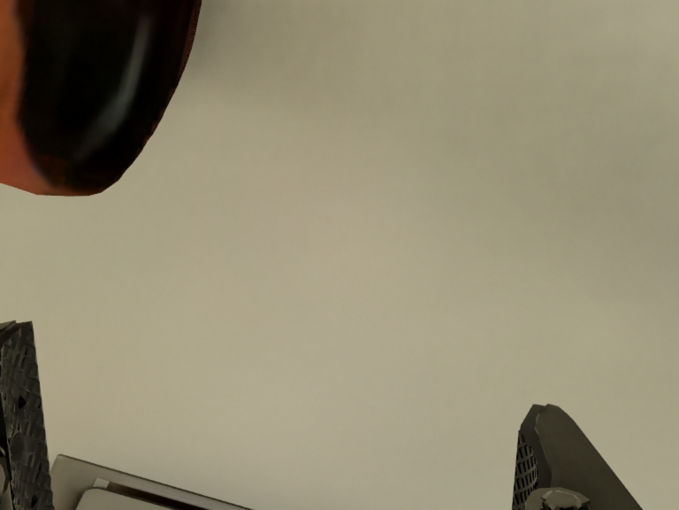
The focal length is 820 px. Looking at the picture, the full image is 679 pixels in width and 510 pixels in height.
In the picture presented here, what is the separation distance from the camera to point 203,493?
1.452ft

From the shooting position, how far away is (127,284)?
0.353 meters

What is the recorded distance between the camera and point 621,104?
0.300 metres

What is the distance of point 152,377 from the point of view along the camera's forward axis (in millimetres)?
388

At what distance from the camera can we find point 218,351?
37.7 cm

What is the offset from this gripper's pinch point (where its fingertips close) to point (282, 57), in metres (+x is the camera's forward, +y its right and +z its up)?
(0.125, -0.010, 0.103)

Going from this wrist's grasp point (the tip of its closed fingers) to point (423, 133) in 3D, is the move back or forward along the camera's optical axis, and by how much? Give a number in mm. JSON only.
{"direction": "forward", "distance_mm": 143}

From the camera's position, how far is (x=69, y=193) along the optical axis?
0.212m

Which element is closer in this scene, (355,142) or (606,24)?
(606,24)

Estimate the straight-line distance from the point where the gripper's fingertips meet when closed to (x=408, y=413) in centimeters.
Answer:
24.7

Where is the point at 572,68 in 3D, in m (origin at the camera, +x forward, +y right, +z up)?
(0.292, 0.083, 0.066)

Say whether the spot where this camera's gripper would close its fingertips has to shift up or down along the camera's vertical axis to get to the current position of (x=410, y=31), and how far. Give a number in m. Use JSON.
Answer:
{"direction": "up", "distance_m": 0.110}

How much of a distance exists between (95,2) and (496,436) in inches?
11.65

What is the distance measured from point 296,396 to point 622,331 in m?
0.154

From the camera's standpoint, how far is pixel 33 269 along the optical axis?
0.348 metres

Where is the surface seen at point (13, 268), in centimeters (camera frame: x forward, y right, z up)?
(34.8, -13.8, -0.6)

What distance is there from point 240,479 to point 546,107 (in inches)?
9.99

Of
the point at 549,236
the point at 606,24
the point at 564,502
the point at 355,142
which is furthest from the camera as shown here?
the point at 549,236

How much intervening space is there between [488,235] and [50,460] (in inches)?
10.09

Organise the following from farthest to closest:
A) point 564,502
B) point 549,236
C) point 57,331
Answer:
point 57,331
point 549,236
point 564,502

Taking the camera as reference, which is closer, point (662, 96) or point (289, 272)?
point (662, 96)

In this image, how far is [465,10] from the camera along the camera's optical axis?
0.279 meters

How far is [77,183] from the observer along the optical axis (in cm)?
20.9

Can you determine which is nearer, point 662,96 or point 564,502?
point 564,502

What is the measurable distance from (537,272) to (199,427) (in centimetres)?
18.4

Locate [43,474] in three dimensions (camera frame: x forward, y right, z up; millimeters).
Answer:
(139, -50, -37)

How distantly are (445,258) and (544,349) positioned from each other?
72 mm
